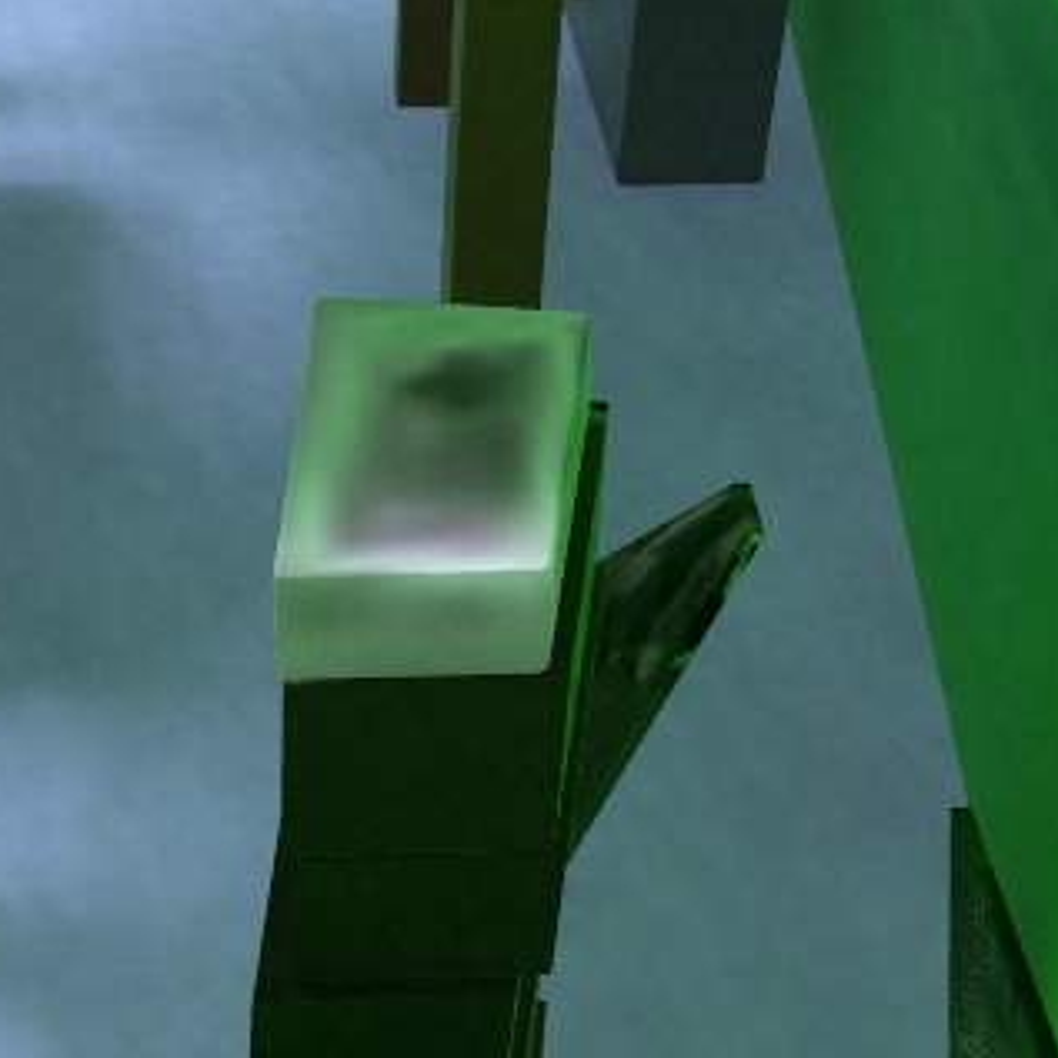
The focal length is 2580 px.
What's the minimum gripper opening that fits around the white box seen at <438, 552>? Around 9.6 centimeters, I'd say.
depth of the white box seen at <438, 552> About 82.2 centimeters from the camera.
